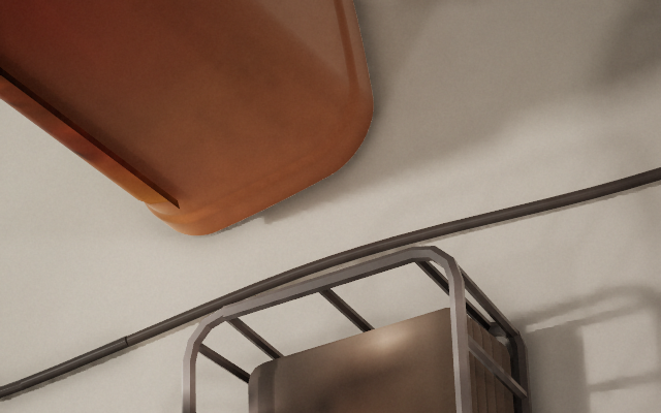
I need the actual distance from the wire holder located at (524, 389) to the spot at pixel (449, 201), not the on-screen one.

about 9.6 cm

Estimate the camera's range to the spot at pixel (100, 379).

about 106.0 cm

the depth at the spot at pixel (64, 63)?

about 95.5 cm

